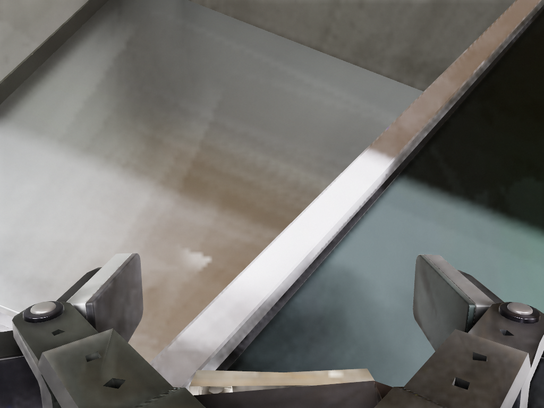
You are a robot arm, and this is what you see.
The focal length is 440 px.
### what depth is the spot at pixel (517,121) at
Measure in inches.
Its depth is about 11.0 inches.

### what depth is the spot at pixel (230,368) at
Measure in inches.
Its depth is about 6.5 inches.

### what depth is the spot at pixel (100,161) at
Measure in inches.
Its depth is about 22.4 inches.

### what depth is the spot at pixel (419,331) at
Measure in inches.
Its depth is about 7.4 inches.

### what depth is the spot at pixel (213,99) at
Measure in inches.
Its depth is about 26.3 inches.

